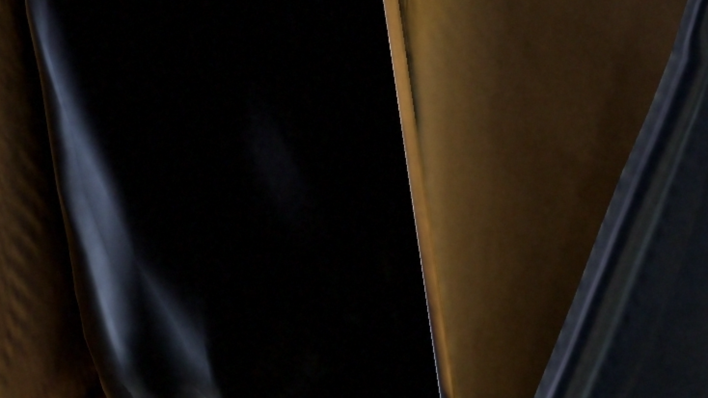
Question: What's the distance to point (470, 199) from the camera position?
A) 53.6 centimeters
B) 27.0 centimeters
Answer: A

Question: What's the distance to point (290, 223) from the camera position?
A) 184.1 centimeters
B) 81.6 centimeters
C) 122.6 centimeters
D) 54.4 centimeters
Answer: D

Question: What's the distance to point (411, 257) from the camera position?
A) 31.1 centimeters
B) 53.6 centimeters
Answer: B

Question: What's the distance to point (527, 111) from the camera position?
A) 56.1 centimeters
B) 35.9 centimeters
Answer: A

